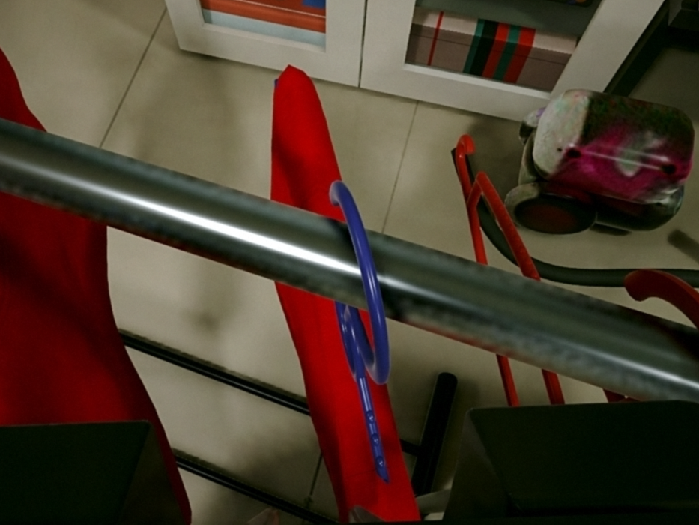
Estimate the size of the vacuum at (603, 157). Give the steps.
Physical size ≈ 22.3 cm
Edges: (589, 227), (616, 95)
Size in the image = √((616 - 589)² + (227 - 95)²) = 135 px
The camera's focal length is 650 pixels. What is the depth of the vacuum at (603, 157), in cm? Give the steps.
Distance = focal length · physical size / size in the image = 650 · 22.3 / 135 = 107.4 cm
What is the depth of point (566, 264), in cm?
116.3
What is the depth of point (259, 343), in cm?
114.5
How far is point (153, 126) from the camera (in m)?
1.342
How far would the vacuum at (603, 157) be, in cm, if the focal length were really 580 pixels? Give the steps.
Distance = focal length · physical size / size in the image = 580 · 22.3 / 135 = 95.8 cm
